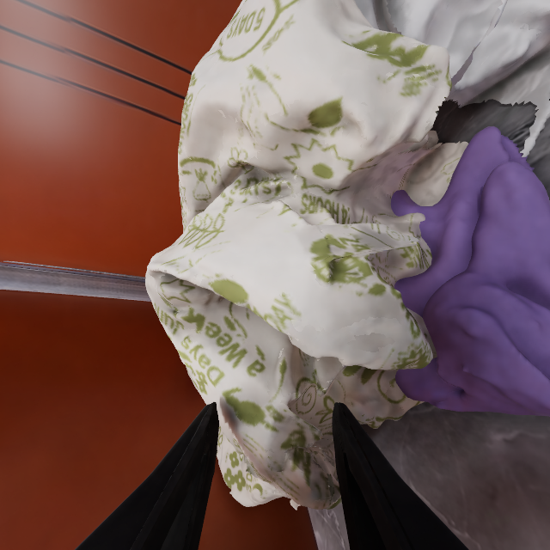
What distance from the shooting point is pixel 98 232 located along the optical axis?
1.473ft

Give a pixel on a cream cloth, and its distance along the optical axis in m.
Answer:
(308, 205), 0.098 m

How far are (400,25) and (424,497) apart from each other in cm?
24.9

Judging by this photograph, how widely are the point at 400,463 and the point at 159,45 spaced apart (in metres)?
0.559

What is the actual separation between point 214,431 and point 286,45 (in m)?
0.137

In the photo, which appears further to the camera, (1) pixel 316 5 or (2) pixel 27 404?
(2) pixel 27 404

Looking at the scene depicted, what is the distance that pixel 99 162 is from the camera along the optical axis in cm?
39.1

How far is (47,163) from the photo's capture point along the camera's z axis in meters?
0.375

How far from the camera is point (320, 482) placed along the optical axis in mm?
88

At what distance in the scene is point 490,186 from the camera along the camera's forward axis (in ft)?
0.358

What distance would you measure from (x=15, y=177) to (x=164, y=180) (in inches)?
8.89

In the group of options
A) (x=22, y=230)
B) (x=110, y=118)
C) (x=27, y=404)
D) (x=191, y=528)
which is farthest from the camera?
(x=22, y=230)

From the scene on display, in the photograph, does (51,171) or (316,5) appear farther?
(51,171)

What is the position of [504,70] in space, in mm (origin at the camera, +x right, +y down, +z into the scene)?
(107, -96, 107)

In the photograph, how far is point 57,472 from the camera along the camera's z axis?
25.2 centimetres

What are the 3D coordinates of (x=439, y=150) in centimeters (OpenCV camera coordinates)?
(11.0, -8.3, 15.2)

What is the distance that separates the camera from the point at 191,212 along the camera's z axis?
13.0 cm

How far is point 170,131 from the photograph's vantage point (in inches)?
15.46
